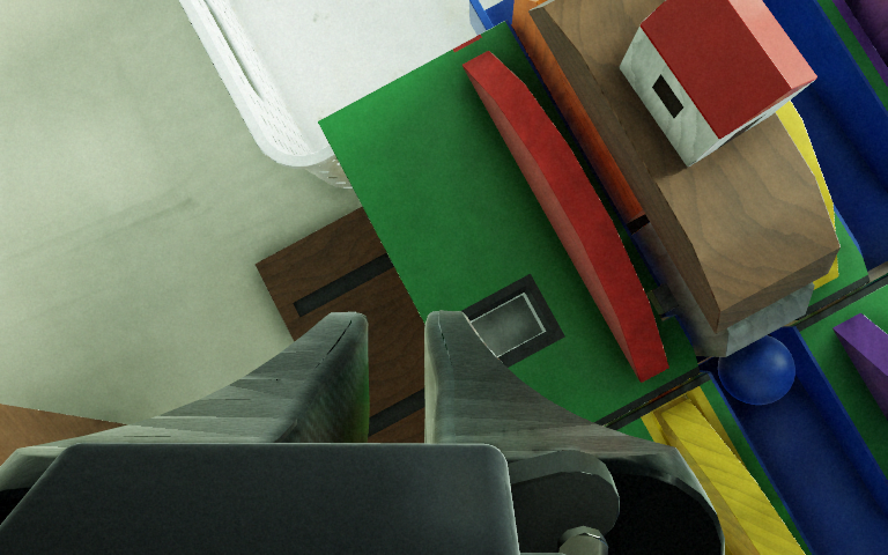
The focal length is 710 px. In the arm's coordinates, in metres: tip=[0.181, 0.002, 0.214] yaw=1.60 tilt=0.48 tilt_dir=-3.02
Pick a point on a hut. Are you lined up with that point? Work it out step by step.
Hut: at (694, 51)
Spot straight below the gripper: (448, 352)
Offset right in the image ≈ 0.060 m
Offset up in the image ≈ 0.062 m
Image right, in the arm's axes = (cos(yaw), sin(yaw)) = (cos(1.60), sin(1.60)) = (-0.029, 1.000)
Image up, in the arm's axes = (-sin(yaw), cos(yaw)) = (-1.000, -0.029)
Move = offset right · image right + offset up · image up = 0.060 · (-0.029, 1.000) + 0.062 · (-1.000, -0.029) = (-0.064, 0.058) m
Target = tip + move = (0.181, 0.002) + (-0.064, 0.058) = (0.117, 0.060) m
Distance to move = √((-0.064)² + 0.058²) = 0.086 m
Lined up (within 0.02 m)? 0.086 ≥ 0.02, so no
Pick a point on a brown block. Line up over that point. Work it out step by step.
Brown block: at (774, 214)
Spot straight below the gripper: (448, 352)
Offset right in the image ≈ 0.086 m
Offset up in the image ≈ 0.034 m
Image right, in the arm's axes = (cos(yaw), sin(yaw)) = (cos(1.60), sin(1.60)) = (-0.029, 1.000)
Image up, in the arm's axes = (-sin(yaw), cos(yaw)) = (-1.000, -0.029)
Move = offset right · image right + offset up · image up = 0.086 · (-0.029, 1.000) + 0.034 · (-1.000, -0.029) = (-0.036, 0.085) m
Target = tip + move = (0.181, 0.002) + (-0.036, 0.085) = (0.145, 0.087) m
Distance to move = √((-0.036)² + 0.085²) = 0.092 m
Lined up before the move (within 0.02 m)? 0.092 ≥ 0.02, so no
